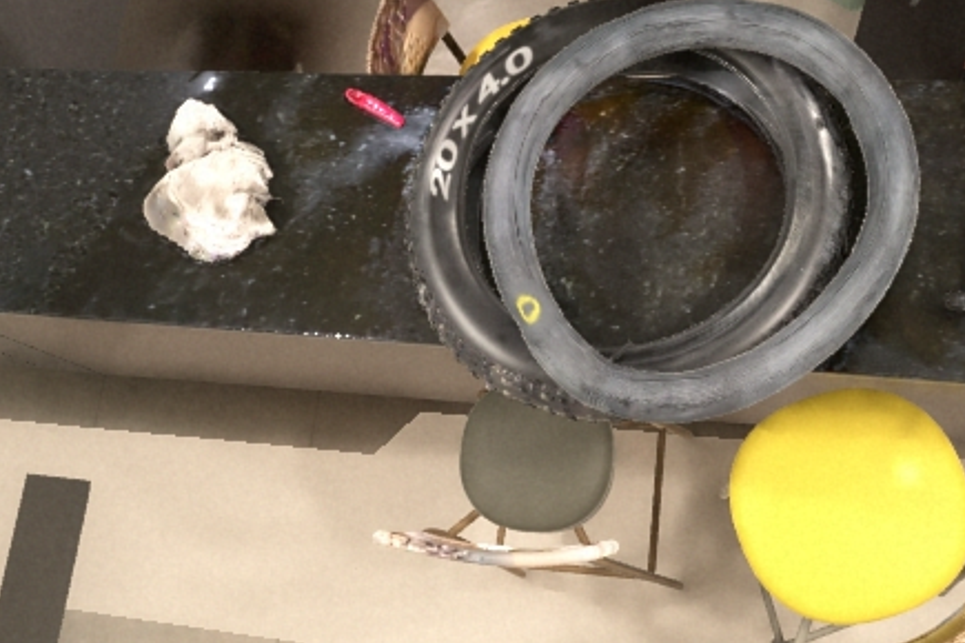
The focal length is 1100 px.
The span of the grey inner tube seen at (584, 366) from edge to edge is 0.5 m.
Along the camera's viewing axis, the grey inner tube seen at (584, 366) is 1.3 m out.
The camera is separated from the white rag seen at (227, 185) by 1.6 m.
